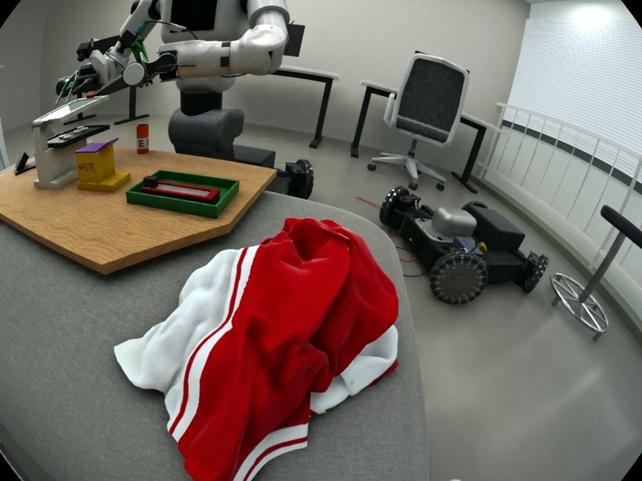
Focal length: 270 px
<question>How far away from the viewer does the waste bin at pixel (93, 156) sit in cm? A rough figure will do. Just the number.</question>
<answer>25</answer>
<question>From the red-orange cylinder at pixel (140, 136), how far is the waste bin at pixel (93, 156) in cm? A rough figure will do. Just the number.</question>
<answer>18</answer>
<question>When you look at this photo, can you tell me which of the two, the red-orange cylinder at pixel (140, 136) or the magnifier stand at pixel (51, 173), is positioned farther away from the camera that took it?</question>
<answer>red-orange cylinder</answer>
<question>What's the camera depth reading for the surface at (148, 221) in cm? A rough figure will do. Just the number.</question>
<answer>25</answer>
